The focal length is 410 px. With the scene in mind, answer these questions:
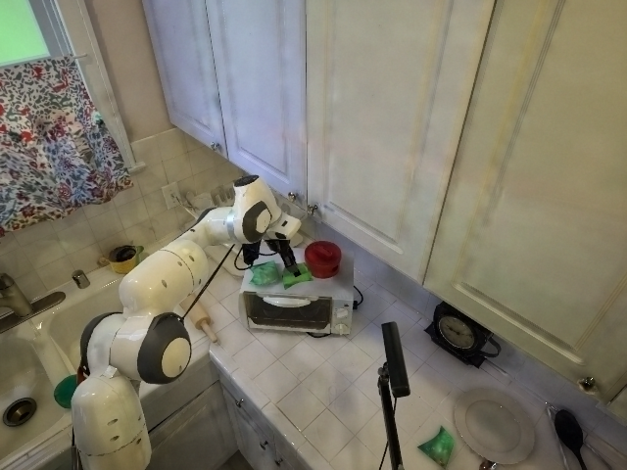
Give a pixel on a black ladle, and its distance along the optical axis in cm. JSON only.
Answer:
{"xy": [573, 430], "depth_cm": 115.1}

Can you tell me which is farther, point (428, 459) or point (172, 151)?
point (172, 151)

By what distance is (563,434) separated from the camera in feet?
3.784

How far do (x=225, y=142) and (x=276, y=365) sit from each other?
0.728m

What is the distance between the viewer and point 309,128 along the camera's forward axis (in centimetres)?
96.8

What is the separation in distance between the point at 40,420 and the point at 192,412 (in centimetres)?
49.0

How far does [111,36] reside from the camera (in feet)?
4.238

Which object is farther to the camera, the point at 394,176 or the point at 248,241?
the point at 248,241

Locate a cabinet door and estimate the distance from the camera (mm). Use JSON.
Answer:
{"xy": [375, 187], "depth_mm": 892}

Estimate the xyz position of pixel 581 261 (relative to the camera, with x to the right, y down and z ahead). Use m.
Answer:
(0.410, 0.041, 0.634)

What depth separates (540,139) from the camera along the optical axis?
596 millimetres

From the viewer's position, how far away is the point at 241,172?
1924mm

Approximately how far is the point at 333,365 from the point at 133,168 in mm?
1002

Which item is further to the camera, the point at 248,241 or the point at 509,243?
the point at 248,241

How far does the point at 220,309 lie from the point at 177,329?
774 mm

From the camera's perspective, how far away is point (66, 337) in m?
1.545

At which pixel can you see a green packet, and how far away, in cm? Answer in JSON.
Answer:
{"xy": [287, 281], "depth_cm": 125.7}

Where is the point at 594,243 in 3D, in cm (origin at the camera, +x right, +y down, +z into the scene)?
(41.2, 1.2, 60.7)

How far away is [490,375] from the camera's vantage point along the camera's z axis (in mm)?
1293

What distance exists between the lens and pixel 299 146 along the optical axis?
1.028m
